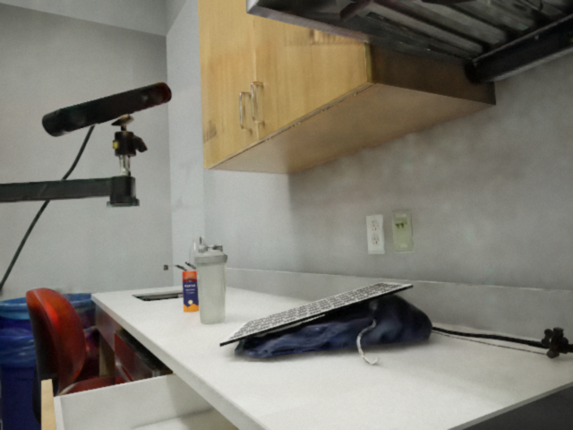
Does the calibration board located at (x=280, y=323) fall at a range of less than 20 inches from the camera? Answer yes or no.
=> no
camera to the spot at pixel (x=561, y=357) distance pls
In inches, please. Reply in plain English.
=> Its depth is about 27.9 inches.
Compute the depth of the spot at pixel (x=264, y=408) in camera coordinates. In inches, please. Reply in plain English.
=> 21.7 inches from the camera.
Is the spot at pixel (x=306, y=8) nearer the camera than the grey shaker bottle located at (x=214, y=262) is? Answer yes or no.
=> yes
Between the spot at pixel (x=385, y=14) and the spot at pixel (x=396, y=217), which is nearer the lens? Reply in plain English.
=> The spot at pixel (x=385, y=14) is nearer.
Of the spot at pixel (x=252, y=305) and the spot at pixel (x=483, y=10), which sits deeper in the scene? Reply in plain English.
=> The more distant is the spot at pixel (x=252, y=305).
